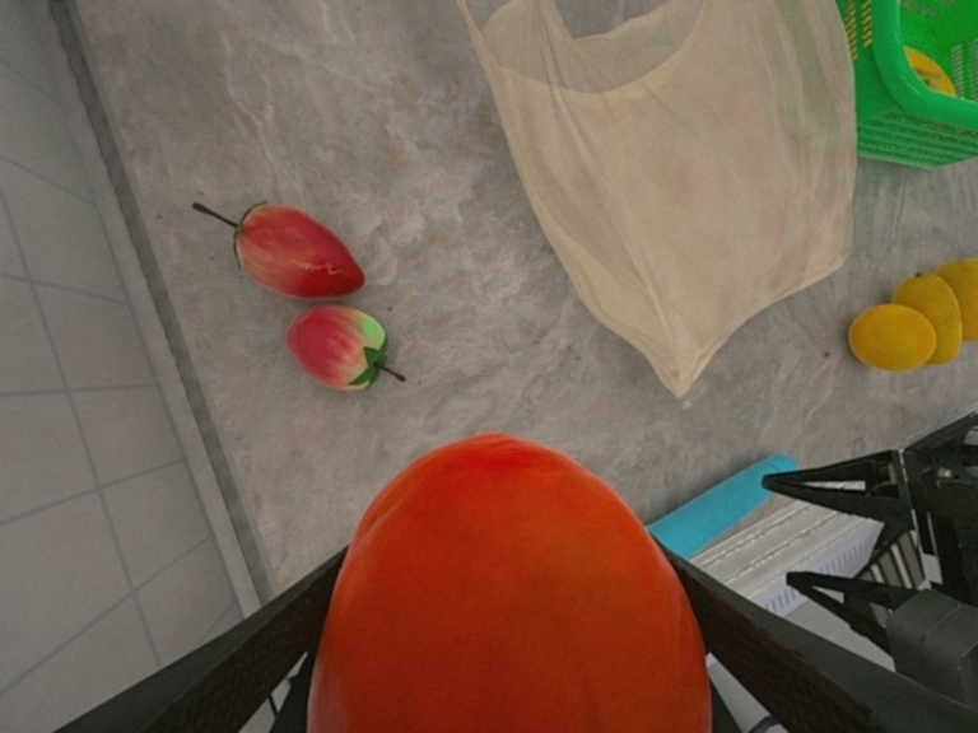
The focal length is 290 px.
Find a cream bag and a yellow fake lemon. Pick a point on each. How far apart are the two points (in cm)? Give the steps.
Cream bag: pixel (647, 136), depth ≈ 20.5 cm
Yellow fake lemon: pixel (906, 350), depth ≈ 33.6 cm
Offset in the image plane ≈ 39.7 cm
Depth offset = 33.6 − 20.5 = 13.1 cm
Distance = √(offset in the image plane² + depth offset²) = √(39.7² + 13.1²) = 41.8 cm
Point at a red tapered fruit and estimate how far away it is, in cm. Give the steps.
Position in the image: (327, 266)
Opposite edges: (252, 279), (302, 211)
Size in the image = √((302 − 252)² + (279 − 211)²) = 84 px
Real size ≈ 5.7 cm
Distance = focal length × real size / size in the image = 290 × 5.7 / 84 = 19.7 cm
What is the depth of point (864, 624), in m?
0.22
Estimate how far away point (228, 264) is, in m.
0.23
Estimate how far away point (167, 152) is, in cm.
21.7
